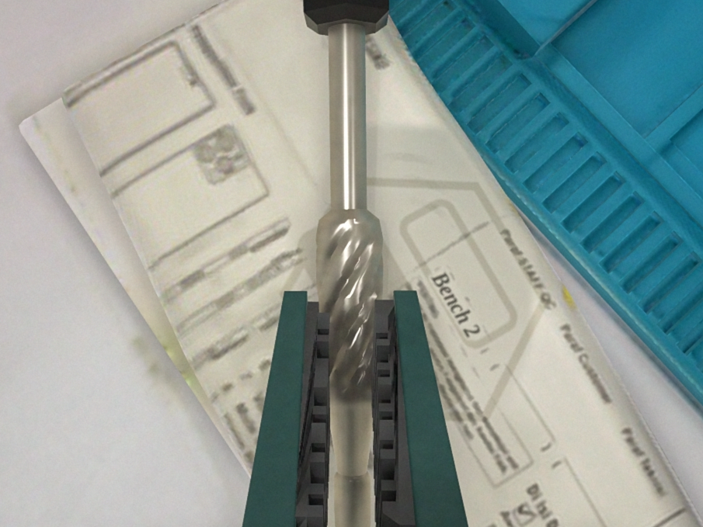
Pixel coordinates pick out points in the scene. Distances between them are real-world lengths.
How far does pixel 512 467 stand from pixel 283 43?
0.334ft

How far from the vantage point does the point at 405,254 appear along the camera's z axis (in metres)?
0.142

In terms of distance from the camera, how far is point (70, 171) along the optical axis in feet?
0.496

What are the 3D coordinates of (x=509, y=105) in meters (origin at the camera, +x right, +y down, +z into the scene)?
(0.036, -0.036, 0.156)

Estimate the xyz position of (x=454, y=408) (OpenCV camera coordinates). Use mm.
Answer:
(21, 30, 140)

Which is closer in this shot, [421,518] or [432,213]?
[421,518]

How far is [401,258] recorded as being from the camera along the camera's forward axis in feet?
0.467

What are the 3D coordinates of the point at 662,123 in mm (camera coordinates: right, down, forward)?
(70, -32, 156)

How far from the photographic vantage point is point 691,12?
0.161 metres

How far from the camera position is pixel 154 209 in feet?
0.468

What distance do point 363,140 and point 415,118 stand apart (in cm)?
2.1

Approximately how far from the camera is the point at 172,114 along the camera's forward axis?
14.4 cm

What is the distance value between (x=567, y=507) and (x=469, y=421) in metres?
0.027

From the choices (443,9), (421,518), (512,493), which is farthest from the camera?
(443,9)

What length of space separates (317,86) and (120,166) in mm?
45

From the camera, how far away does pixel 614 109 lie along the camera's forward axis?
158mm

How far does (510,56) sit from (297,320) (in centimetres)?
8.5

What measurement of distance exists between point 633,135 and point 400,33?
2.26 inches

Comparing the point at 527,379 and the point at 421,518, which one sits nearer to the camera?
the point at 421,518

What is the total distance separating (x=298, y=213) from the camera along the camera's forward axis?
142mm

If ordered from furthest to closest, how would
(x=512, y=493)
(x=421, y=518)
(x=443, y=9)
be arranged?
1. (x=443, y=9)
2. (x=512, y=493)
3. (x=421, y=518)

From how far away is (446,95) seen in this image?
156mm

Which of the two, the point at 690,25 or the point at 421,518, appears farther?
the point at 690,25
